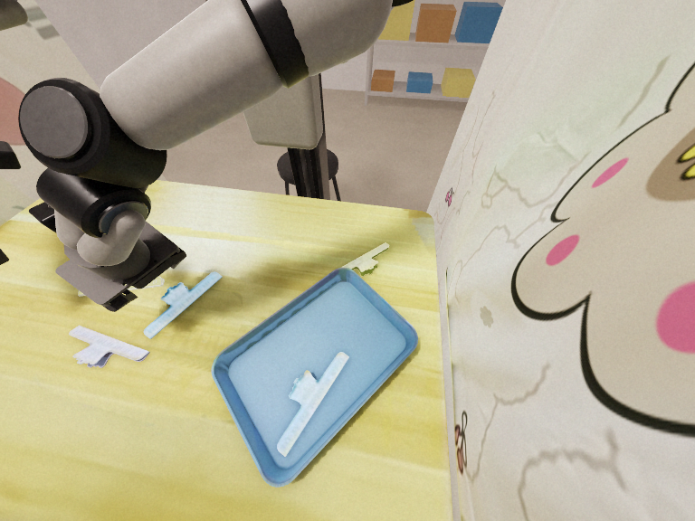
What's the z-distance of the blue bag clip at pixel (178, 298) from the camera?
About 16.4 inches.

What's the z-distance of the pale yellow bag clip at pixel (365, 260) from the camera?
About 18.3 inches.

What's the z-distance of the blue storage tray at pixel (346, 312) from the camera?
About 16.2 inches.

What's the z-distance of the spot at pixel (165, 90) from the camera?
About 6.2 inches.

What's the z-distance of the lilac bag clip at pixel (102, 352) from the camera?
About 14.2 inches.

